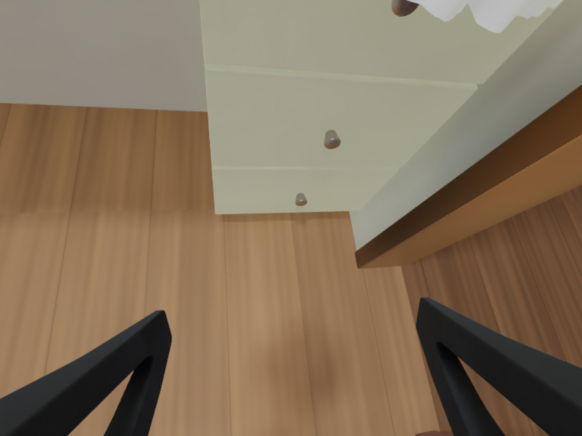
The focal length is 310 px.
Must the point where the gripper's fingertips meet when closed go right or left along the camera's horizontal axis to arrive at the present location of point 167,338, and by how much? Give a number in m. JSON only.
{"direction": "left", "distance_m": 0.044}

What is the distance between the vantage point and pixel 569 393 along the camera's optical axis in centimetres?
5.5

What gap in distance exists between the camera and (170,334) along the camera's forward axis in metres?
0.113

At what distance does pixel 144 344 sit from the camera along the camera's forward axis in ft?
0.308

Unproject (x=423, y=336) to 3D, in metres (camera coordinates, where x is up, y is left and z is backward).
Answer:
(-0.041, -0.046, -0.108)

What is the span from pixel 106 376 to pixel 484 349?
9.1 cm

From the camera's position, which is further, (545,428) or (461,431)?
(461,431)

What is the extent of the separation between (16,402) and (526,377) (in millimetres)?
99

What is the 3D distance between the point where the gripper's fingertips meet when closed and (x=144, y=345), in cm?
4.8

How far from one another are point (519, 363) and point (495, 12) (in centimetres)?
25.9

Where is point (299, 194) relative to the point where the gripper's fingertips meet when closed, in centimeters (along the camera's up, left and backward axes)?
(8.2, -1.6, -49.6)

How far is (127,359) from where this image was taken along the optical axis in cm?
8.5

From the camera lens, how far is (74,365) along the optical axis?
2.88 inches

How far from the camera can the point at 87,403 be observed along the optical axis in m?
0.070

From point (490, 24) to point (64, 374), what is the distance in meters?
0.311

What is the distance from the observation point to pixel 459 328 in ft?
0.277

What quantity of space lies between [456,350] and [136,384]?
0.310ft

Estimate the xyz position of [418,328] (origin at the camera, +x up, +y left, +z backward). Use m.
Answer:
(-0.039, -0.046, -0.112)

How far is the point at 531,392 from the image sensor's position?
0.061m

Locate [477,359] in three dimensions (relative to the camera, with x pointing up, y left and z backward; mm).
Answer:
(-35, -46, -78)

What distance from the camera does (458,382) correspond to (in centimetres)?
9.3

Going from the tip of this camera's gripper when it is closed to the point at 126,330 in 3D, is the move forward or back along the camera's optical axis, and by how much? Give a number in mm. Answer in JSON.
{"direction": "back", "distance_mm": 20}

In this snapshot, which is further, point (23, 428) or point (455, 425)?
point (455, 425)

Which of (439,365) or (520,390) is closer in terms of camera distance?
(520,390)

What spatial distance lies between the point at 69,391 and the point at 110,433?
33 mm
